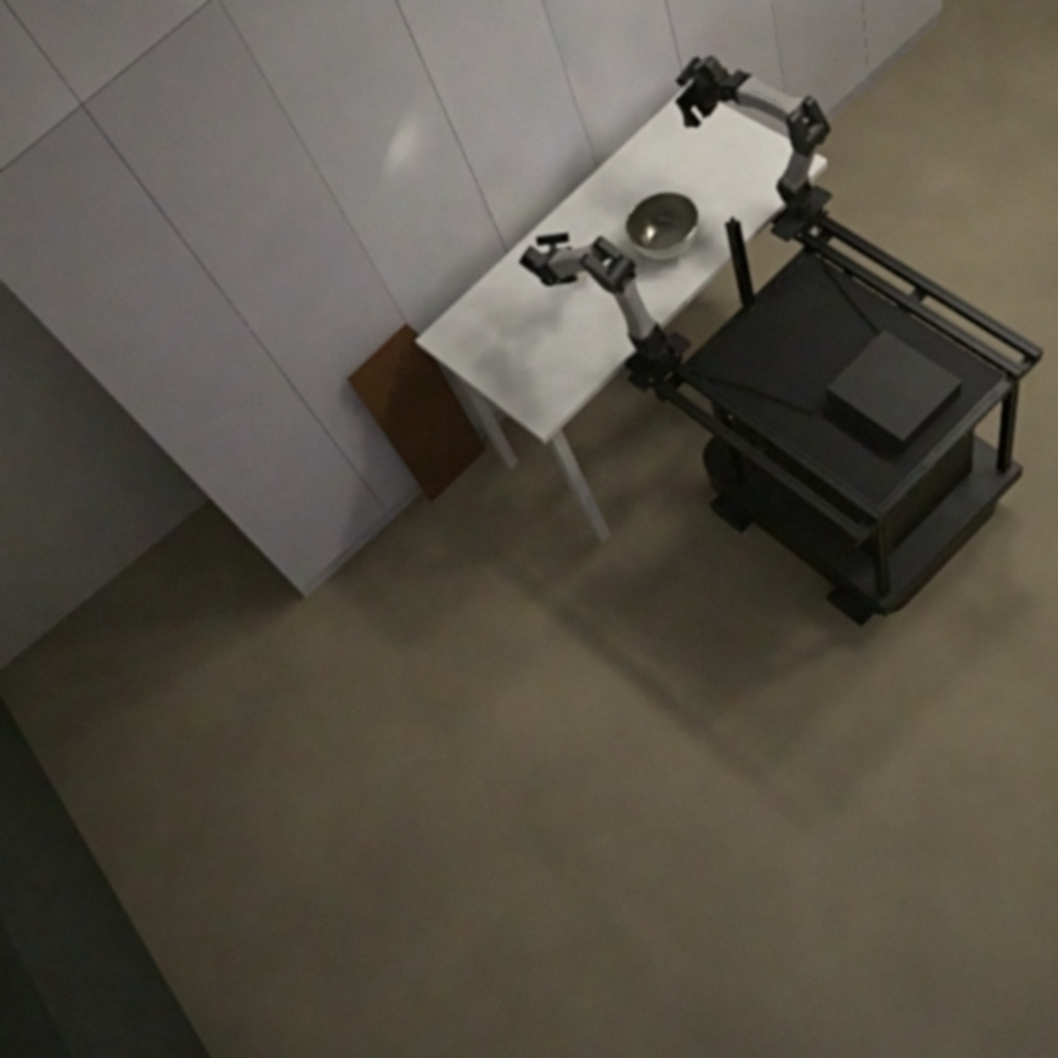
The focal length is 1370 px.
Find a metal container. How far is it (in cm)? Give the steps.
Pixel: (655, 230)
Edges: (637, 249), (689, 198)
Size in pixels = sqrt((689 - 637)^2 + (249 - 198)^2) = 73 px
True size: about 22.3 cm
Distance = focal length * true size / size in pixels = 1370 * 22.3 / 73 = 418.5 cm
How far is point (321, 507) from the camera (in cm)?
442.7
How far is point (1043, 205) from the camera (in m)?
4.63
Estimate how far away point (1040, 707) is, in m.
3.85
